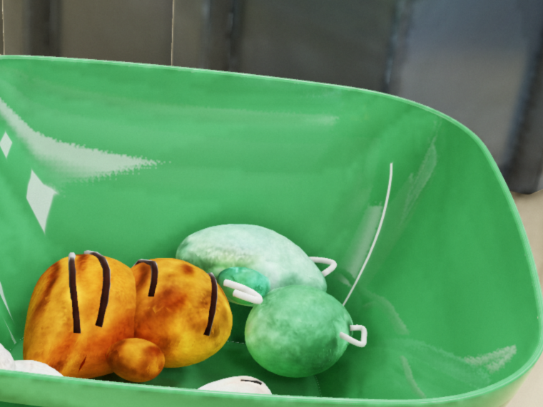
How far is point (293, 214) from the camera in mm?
496

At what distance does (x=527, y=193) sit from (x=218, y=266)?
214 millimetres

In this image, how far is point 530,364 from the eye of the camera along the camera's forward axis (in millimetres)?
344

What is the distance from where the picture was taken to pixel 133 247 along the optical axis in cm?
49.3

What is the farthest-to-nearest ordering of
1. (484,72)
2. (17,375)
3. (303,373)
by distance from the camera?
(484,72), (303,373), (17,375)

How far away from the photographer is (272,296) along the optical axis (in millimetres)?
454

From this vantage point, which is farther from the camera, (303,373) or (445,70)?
(445,70)

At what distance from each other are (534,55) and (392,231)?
0.491 feet

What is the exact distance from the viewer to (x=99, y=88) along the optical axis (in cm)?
49.3

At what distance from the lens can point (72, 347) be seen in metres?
0.428

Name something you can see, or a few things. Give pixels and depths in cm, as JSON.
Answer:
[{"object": "plush tiger", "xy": [81, 304], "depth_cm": 43.3}]

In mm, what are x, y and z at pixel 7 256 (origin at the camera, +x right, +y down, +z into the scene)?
(-89, 18, 483)

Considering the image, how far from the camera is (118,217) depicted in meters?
0.494

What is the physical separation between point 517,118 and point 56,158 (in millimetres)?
215

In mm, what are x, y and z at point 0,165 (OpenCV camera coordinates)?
(-92, -13, 487)

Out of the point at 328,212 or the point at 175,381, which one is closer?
the point at 175,381

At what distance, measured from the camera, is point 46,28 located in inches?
26.38

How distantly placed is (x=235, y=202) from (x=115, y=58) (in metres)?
0.170
